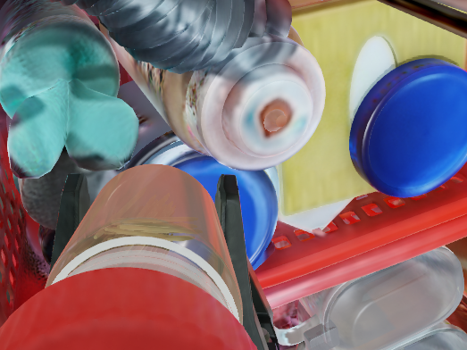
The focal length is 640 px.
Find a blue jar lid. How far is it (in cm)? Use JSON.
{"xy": [429, 128], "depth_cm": 35.5}
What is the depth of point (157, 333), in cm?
7.3
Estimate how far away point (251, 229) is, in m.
0.333
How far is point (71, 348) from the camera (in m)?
0.073
